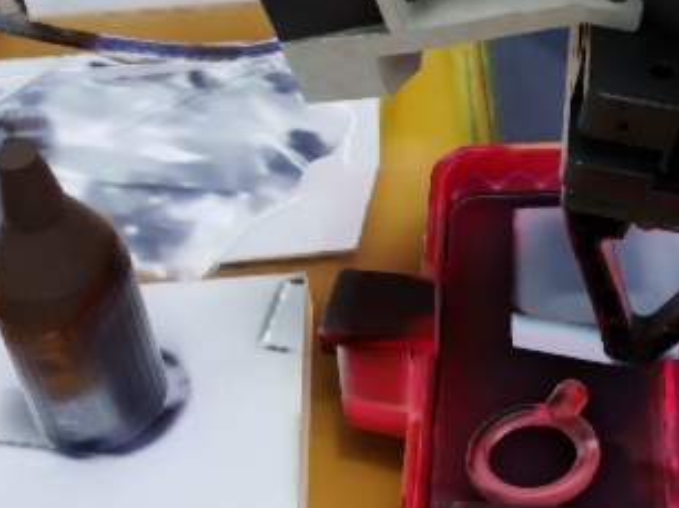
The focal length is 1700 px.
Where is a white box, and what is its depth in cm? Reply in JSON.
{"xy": [171, 473], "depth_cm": 44.8}
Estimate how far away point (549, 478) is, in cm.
45.1
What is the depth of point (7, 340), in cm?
43.1
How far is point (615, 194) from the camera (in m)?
0.39
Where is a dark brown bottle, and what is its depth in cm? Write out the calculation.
Position in the image: (52, 247)
Opposite edges: (2, 335), (141, 289)
Size in the image = sqrt((141 - 2)^2 + (335 - 289)^2) = 146 px
Physical size: about 3.7 cm
Depth = focal length * physical size / size in the image = 1700 * 3.7 / 146 = 43.1 cm
